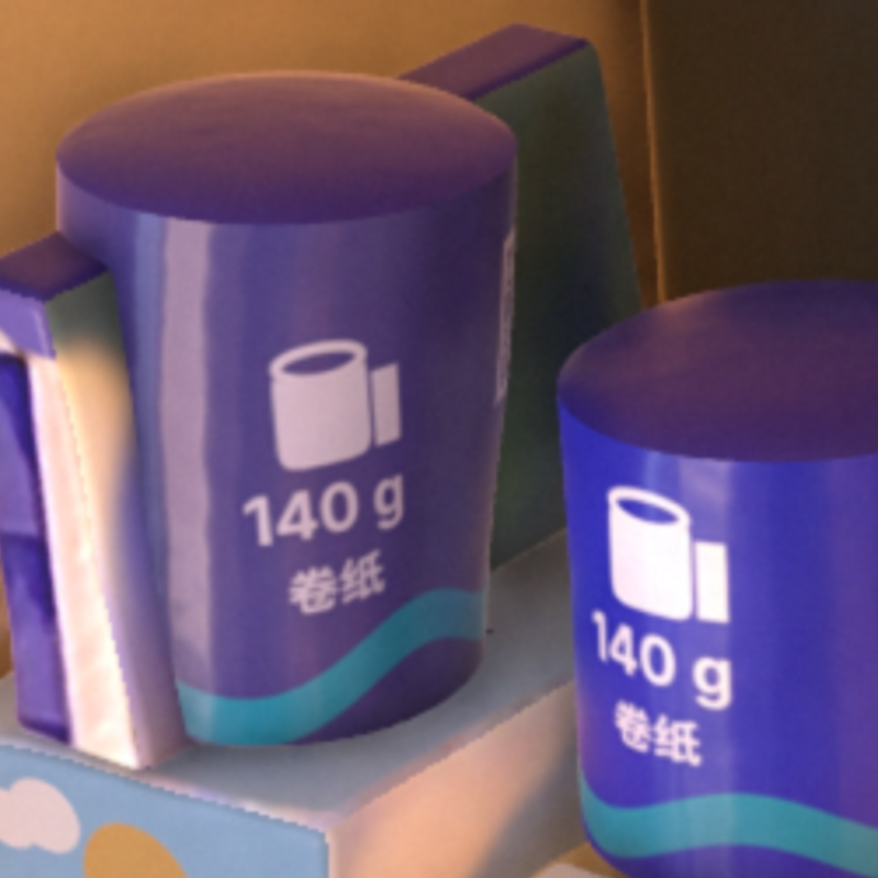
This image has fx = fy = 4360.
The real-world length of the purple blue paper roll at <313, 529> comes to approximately 157 millimeters.
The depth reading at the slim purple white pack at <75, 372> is 960 millimeters.
